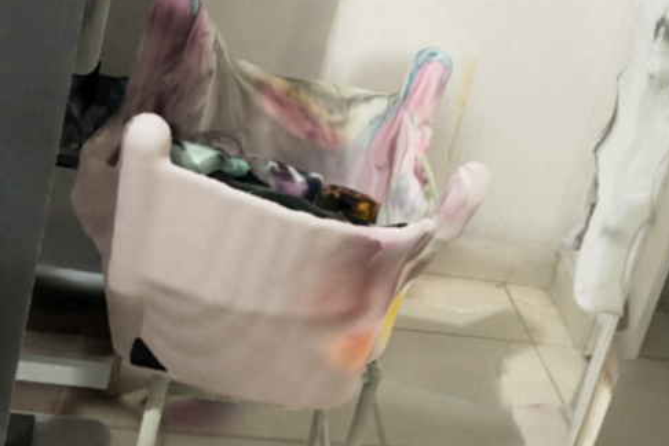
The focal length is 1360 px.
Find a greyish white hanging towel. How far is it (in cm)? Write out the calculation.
Pixel: (646, 97)
Edge pixels: (599, 137), (664, 157)
Span in the image = √((664 - 599)² + (157 - 137)²) = 68 px
Real span ≈ 12.2 cm
Distance from the camera = focal length × real span / span in the image = 1360 × 12.2 / 68 = 244.0 cm
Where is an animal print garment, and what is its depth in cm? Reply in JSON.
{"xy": [339, 200], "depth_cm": 220.9}
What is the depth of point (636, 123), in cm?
235.3
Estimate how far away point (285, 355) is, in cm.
201.7
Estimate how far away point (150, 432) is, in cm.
215.3
